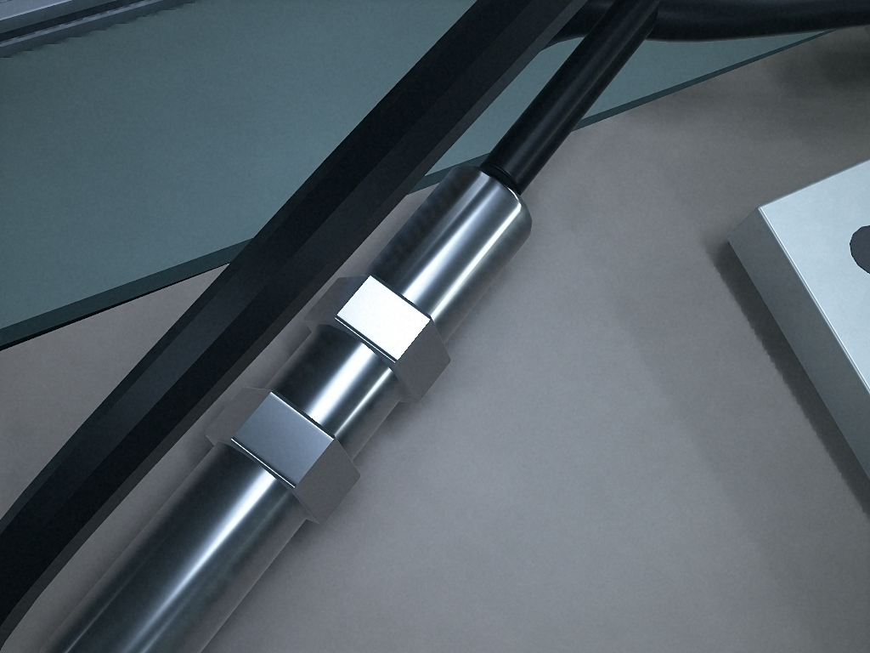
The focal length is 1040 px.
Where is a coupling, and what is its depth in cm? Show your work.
Pixel: (377, 313)
Endpoints: (239, 391), (355, 482)
Size in the image = √((355 - 239)² + (482 - 391)²) = 147 px
Actual size ≈ 2.6 cm
Distance = focal length · actual size / size in the image = 1040 · 2.6 / 147 = 18.4 cm
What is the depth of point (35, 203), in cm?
52.7
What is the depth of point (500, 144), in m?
0.202
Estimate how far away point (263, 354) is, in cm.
20.6
